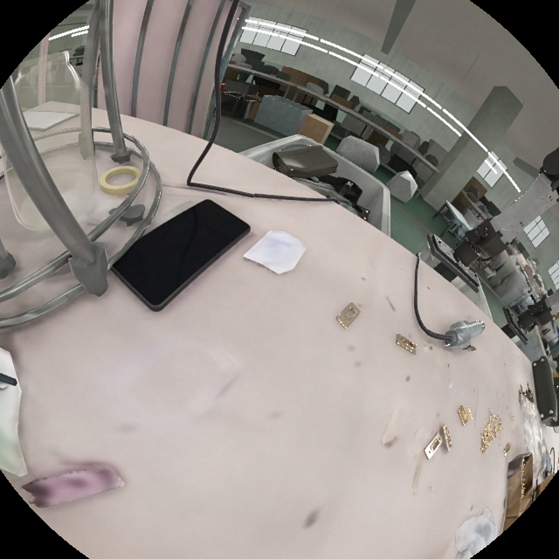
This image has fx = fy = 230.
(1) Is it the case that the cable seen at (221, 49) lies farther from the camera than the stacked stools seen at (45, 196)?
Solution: yes
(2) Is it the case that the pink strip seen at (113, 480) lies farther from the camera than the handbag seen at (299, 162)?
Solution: no
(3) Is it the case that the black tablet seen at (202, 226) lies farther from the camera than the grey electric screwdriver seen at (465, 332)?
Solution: no
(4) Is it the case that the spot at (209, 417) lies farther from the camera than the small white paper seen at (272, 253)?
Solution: no
